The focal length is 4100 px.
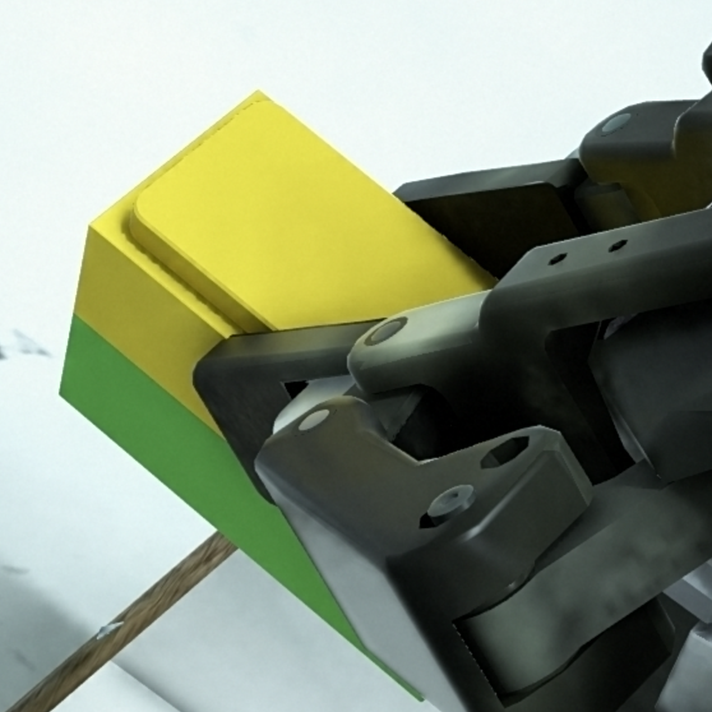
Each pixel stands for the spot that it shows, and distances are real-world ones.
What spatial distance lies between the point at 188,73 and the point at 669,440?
1.018ft

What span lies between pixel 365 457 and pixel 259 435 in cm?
6.7

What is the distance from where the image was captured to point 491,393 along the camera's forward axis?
17.78 inches

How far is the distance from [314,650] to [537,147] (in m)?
0.27

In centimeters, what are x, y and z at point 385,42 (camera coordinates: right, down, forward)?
(0.5, -5.5, 72.3)

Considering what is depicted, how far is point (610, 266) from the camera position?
43.2 cm

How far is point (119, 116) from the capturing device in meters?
0.69

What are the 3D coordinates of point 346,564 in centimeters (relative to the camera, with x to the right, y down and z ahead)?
(-0.1, 2.2, 42.7)

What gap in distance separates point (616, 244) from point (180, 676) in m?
0.56

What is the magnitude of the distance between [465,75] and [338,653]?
0.26 m

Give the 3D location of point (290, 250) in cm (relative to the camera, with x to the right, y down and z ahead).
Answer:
(-0.8, -1.3, 50.5)

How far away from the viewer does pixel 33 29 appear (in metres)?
0.70

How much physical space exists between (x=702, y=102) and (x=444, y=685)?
0.09m

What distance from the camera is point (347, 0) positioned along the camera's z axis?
0.73m

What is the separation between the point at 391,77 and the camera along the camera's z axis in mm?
717

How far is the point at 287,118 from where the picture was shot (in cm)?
51.6

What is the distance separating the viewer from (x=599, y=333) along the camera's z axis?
1.442 ft

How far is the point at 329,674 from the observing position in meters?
0.96
